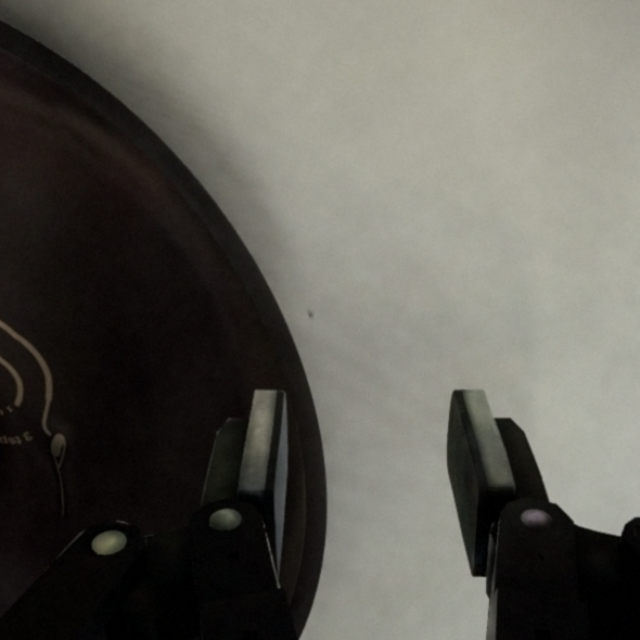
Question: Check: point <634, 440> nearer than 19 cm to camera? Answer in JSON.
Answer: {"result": false}

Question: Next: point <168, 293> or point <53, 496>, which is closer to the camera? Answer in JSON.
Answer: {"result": "point <168, 293>"}

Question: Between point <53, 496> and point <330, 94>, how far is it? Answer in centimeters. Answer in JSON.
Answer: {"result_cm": 20.6}

